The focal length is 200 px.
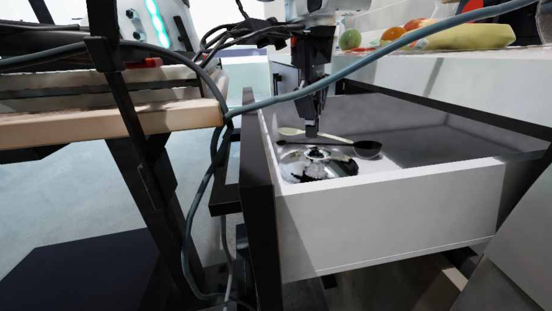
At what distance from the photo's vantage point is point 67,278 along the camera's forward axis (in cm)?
65.5

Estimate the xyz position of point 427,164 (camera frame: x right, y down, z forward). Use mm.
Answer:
(259, 16, 335)

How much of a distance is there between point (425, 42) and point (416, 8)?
0.91 metres

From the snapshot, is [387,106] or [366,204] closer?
[366,204]

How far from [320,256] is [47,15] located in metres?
0.95

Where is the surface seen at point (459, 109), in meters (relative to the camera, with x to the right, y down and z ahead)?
(0.198, -0.049, 0.213)

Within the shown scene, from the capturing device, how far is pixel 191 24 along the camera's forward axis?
418 mm

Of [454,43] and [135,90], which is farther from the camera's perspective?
[454,43]

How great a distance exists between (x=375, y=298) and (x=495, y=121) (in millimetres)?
370

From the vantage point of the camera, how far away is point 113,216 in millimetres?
1334

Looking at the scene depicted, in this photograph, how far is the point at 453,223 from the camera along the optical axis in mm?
183

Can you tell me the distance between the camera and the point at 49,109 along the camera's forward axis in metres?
0.24

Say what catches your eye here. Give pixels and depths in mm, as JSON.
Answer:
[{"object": "thick blue-grey cable", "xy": [246, 107], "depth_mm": 231}, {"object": "blue cable", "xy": [492, 10], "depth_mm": 172}]

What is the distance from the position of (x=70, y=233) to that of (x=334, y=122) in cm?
161.4

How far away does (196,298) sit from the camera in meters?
0.73

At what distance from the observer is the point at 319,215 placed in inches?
6.09

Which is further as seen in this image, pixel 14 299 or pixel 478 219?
pixel 14 299

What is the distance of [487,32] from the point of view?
263 mm
